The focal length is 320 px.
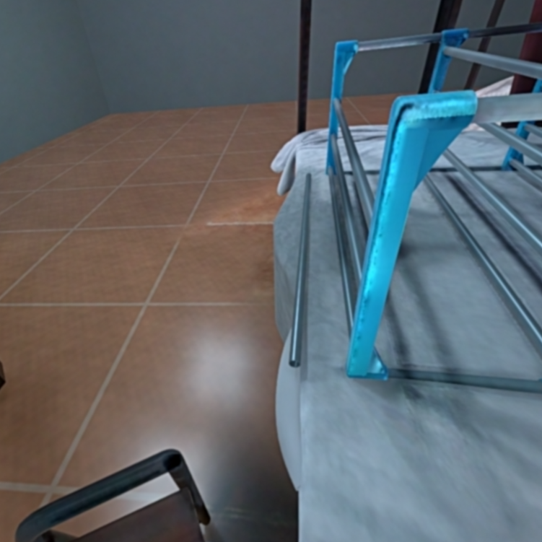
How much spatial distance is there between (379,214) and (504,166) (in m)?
0.70

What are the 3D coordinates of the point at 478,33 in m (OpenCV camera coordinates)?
(0.358, -0.414, 0.625)

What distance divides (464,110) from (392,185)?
0.05 meters

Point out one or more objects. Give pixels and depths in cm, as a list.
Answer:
- rack (299, 299): 40.8 cm

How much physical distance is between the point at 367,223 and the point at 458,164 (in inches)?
14.58

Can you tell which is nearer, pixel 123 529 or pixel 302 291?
pixel 123 529

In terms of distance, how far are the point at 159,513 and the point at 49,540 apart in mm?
107

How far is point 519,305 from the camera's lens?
0.38m

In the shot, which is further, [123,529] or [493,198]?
[493,198]

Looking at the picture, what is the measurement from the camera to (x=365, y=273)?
10.11 inches

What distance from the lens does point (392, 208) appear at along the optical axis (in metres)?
0.22

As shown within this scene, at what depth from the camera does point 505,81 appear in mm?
1184

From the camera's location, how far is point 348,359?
32.8 centimetres

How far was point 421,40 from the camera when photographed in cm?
63.3

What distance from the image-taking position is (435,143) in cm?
19.8

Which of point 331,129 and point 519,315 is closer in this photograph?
point 519,315

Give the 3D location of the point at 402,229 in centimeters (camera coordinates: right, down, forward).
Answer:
(8.8, -2.7, 23.0)

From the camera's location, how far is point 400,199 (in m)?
0.22
